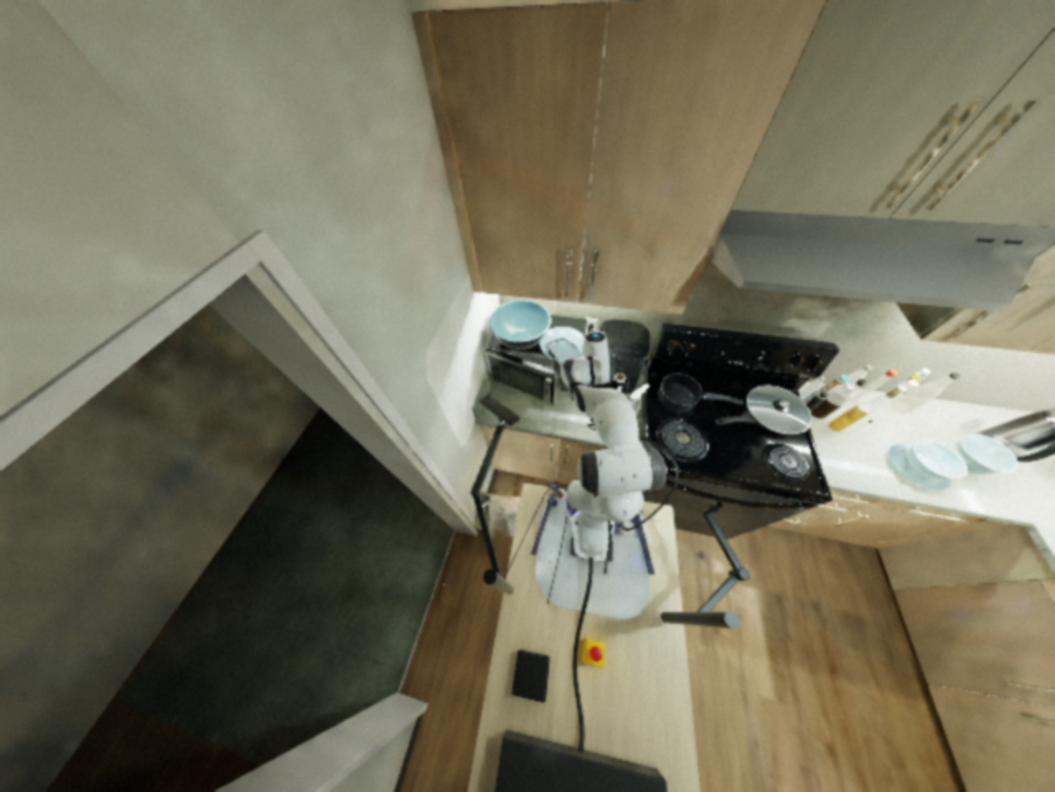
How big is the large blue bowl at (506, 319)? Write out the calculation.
Real size ≈ 29.8 cm
Edge pixels: (489, 325), (550, 325)
Apparent size = 550 − 489 = 61 px
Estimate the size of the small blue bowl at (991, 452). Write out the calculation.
Real size ≈ 19.1 cm
Edge pixels: (969, 472), (999, 442)
Apparent size = √((999 − 969)² + (472 − 442)²) = 42 px
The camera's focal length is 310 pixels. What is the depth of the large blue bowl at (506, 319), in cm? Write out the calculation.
Depth = focal length × real size ÷ apparent size = 310 × 29.8 ÷ 61 = 151.4 cm
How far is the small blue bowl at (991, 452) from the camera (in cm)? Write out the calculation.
Depth = focal length × real size ÷ apparent size = 310 × 19.1 ÷ 42 = 141.0 cm
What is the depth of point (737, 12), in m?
0.622
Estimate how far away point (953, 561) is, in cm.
152.6
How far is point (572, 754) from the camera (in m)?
0.929
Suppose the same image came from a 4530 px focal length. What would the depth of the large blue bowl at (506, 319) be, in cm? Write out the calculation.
Depth = focal length × real size ÷ apparent size = 4530 × 29.8 ÷ 61 = 2213.0 cm
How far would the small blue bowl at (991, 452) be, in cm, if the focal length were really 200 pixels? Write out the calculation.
Depth = focal length × real size ÷ apparent size = 200 × 19.1 ÷ 42 = 91.0 cm
